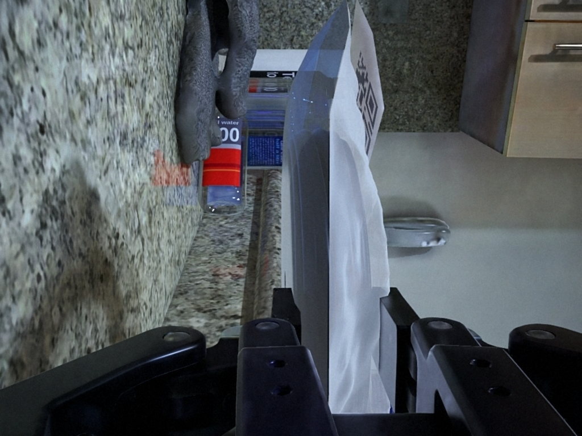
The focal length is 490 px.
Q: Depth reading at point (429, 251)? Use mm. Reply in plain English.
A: Relative to the camera, point (429, 251) sits at a depth of 1490 mm.
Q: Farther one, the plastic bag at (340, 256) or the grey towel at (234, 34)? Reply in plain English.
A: Of the plastic bag at (340, 256) and the grey towel at (234, 34), the one sitting further away is the grey towel.
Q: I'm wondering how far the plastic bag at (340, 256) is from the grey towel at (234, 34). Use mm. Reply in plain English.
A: The distance of the grey towel at (234, 34) from the plastic bag at (340, 256) is about 492 mm.
